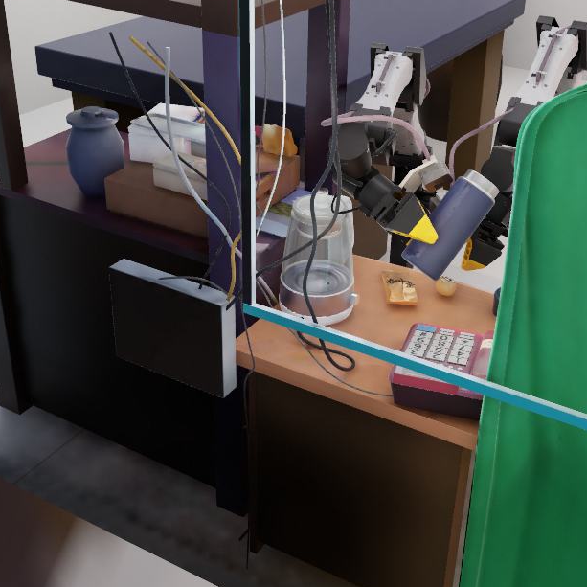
In this photo, of the beige tea packet seen at column 395, row 288 and the dark blue thermos flask seen at column 462, row 202, the one closer to the camera is the dark blue thermos flask.
The blue-grey lidded pot seen at column 103, row 148 sits 5 feet from the camera.
The distance between the lens and the black power cord seen at column 307, row 302 is 4 feet.
